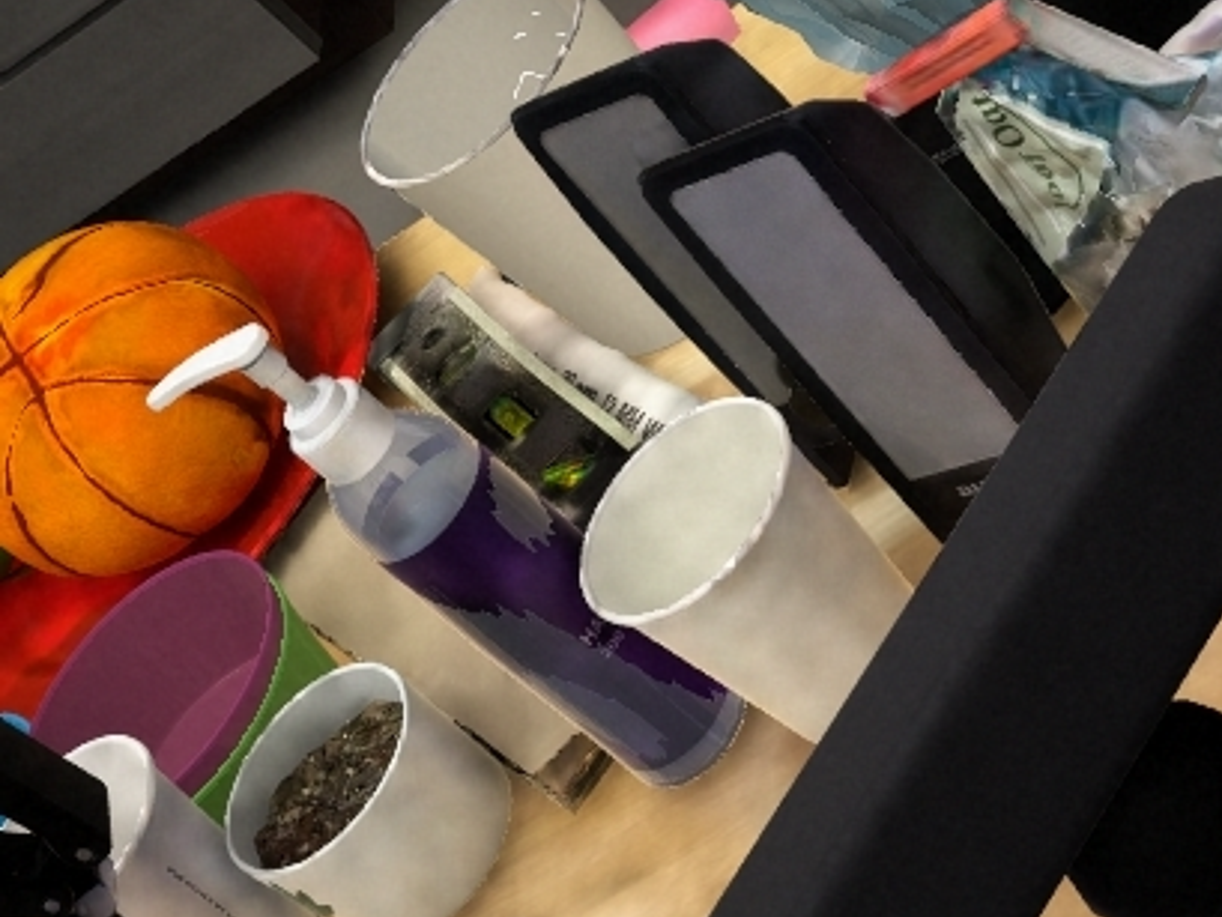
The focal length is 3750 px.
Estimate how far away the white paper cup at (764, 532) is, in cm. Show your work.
Physical size: about 6.8 cm
Edges: (685, 659), (809, 463)
Size in pixels = sqrt((809 - 685)^2 + (659 - 463)^2) = 232 px
Distance from the camera = focal length * physical size / size in pixels = 3750 * 6.8 / 232 = 109.9 cm
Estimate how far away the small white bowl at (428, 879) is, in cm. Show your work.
Physical size: about 7.6 cm
Edges: (305, 907), (438, 708)
Size in pixels = sqrt((438 - 305)^2 + (907 - 708)^2) = 239 px
Distance from the camera = focal length * physical size / size in pixels = 3750 * 7.6 / 239 = 119.2 cm
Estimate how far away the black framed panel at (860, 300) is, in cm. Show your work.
Physical size: about 7.2 cm
Edges: (786, 364), (971, 206)
Size in pixels = sqrt((971 - 786)^2 + (364 - 206)^2) = 243 px
Distance from the camera = focal length * physical size / size in pixels = 3750 * 7.2 / 243 = 111.1 cm
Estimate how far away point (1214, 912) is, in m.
0.513
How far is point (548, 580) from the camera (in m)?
1.115
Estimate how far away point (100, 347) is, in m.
1.386
